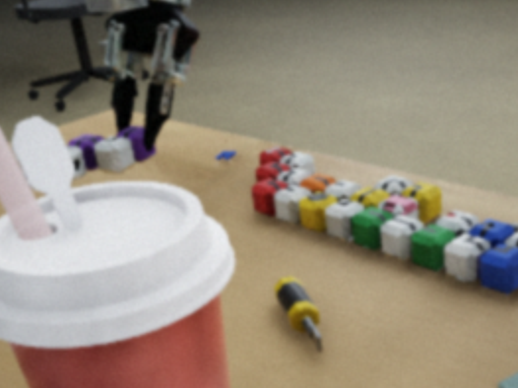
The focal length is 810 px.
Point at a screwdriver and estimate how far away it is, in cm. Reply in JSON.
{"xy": [306, 312], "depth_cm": 56.3}
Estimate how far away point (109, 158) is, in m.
0.74
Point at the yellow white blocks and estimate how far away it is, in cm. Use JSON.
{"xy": [424, 197], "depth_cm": 69.4}
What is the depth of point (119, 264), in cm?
25.0
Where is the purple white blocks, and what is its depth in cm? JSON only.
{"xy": [87, 158], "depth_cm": 75.7}
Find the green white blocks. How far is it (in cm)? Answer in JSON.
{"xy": [365, 223], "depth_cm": 66.2}
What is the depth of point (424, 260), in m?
0.63
